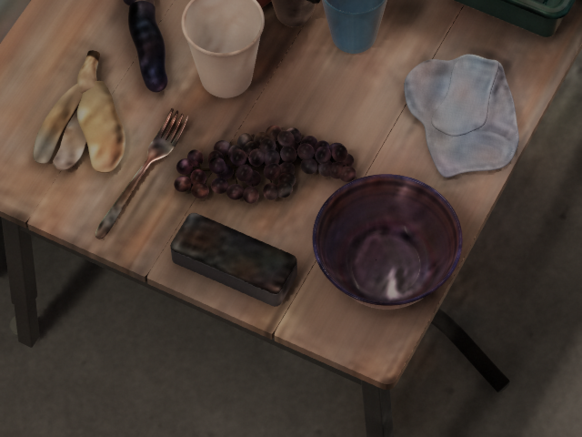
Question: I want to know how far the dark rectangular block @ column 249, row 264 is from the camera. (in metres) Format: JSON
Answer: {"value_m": 2.50}

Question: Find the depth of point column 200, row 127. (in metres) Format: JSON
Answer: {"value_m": 2.62}

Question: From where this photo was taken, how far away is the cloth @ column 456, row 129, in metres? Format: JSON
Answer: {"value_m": 2.61}

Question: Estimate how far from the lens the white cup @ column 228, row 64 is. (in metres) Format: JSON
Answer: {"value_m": 2.56}

